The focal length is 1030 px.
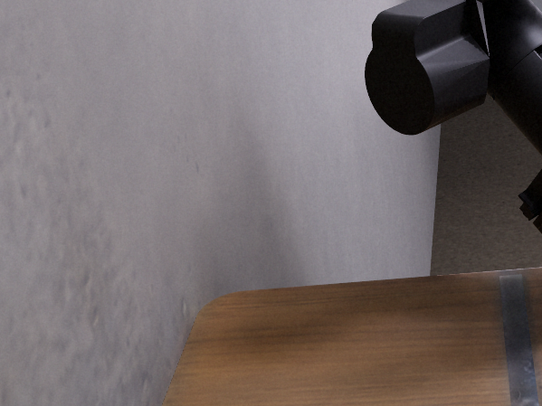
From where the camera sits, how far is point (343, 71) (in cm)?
147.1

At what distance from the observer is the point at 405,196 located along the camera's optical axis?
207.0 centimetres

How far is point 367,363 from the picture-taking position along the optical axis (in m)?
0.646

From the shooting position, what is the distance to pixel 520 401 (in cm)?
58.6

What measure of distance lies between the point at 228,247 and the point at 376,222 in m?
0.839

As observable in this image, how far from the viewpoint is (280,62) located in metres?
1.084

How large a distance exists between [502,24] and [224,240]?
0.998ft

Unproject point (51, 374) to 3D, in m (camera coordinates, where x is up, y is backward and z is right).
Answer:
(-0.086, -0.512, -0.110)

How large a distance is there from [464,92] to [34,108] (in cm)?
24.2

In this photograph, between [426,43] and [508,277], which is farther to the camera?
[508,277]

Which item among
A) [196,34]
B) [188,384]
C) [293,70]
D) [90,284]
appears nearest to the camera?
[90,284]

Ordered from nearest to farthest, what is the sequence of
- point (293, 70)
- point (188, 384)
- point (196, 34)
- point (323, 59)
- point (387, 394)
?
point (387, 394) < point (188, 384) < point (196, 34) < point (293, 70) < point (323, 59)

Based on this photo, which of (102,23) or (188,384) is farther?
(188,384)

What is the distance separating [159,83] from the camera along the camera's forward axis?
0.710 m

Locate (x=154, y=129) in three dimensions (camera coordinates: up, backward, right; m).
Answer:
(0.049, -0.691, -0.078)

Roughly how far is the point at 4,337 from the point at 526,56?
342 millimetres

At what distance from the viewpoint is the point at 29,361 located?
0.492 metres

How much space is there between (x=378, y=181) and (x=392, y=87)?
111.7cm

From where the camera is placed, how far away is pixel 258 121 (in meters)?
0.967

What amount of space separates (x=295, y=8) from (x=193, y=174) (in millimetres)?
477

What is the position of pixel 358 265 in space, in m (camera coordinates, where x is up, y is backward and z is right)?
(-0.087, -1.438, 0.123)

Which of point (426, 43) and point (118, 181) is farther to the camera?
point (118, 181)

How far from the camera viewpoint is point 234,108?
0.891 metres
